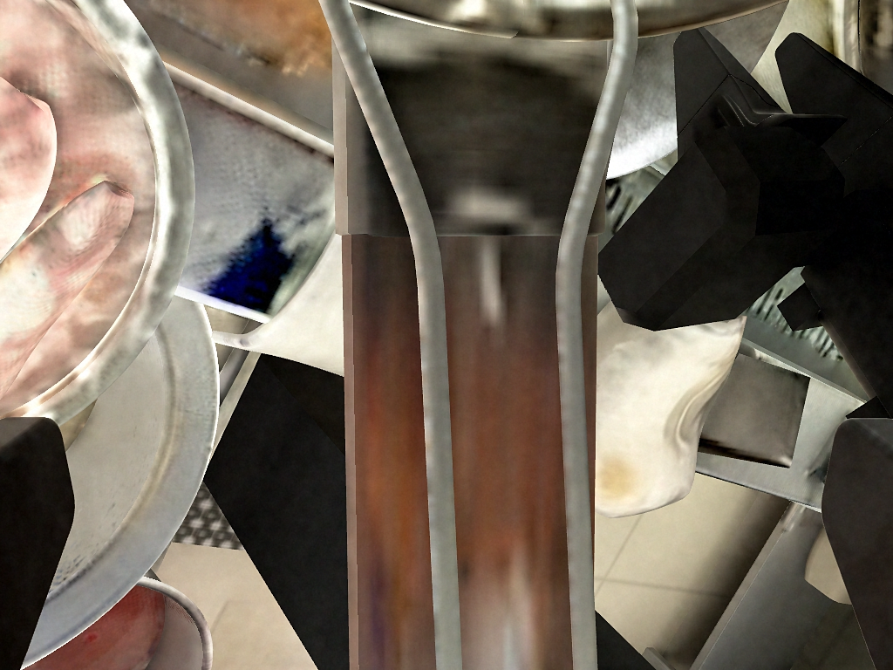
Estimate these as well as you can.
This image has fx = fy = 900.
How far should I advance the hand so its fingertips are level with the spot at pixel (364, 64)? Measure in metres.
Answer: About 0.040m.
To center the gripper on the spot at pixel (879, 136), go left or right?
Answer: Hmm, right.
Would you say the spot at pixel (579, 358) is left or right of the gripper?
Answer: Looks like right.
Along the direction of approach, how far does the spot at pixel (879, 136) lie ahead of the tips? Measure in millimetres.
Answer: Around 246mm forward.
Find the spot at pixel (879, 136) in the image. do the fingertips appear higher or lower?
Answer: In the image, the fingertips appear lower than the spot at pixel (879, 136).
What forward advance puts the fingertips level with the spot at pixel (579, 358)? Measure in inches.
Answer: Still 1.6in.
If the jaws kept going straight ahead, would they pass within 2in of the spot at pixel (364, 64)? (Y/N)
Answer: Y.
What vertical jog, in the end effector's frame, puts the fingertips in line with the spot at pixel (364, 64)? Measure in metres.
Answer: It's 0.030m up.
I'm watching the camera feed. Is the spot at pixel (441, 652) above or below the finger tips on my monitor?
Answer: In the photo, the spot at pixel (441, 652) is below the finger tips.
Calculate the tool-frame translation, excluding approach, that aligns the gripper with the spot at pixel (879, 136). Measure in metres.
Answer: The gripper should go 0.151m right and 0.020m down.
